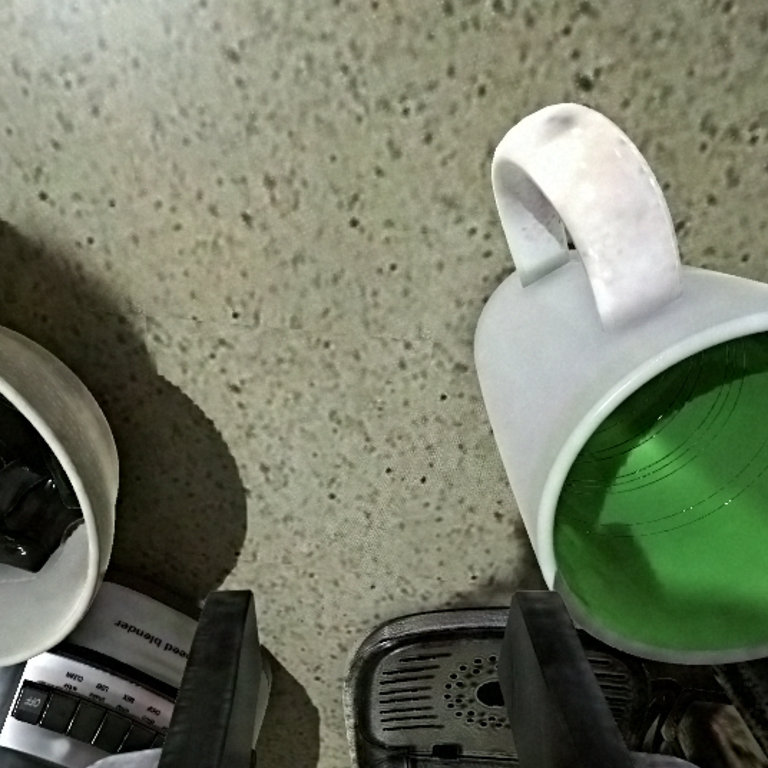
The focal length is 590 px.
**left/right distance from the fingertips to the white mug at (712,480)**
Right 0.110 m

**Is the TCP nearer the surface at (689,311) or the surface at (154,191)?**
The surface at (689,311)

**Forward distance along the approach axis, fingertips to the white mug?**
0.082 m

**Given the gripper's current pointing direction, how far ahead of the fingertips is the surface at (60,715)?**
0.093 m

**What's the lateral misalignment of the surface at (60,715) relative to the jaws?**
Left 0.137 m

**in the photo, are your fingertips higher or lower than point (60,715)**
Higher

